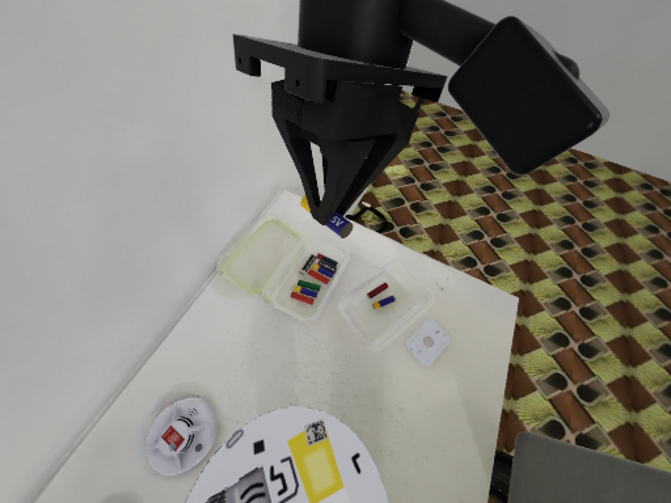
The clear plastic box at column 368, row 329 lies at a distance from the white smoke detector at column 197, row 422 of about 32 cm.
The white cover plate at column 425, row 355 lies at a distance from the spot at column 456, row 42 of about 49 cm.
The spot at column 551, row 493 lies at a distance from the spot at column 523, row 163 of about 50 cm.
